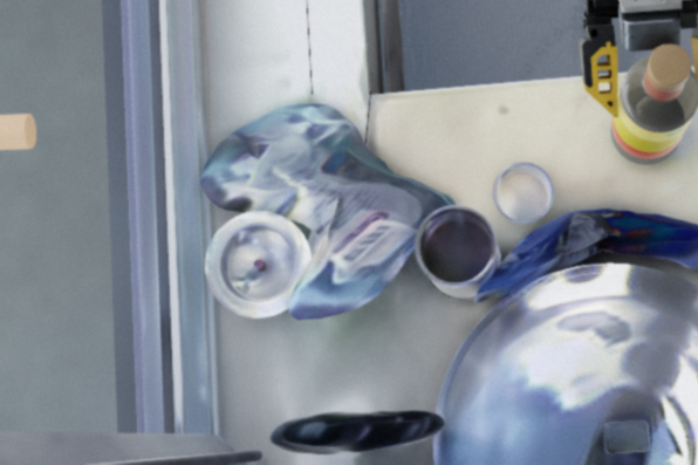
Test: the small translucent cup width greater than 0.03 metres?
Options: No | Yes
Yes
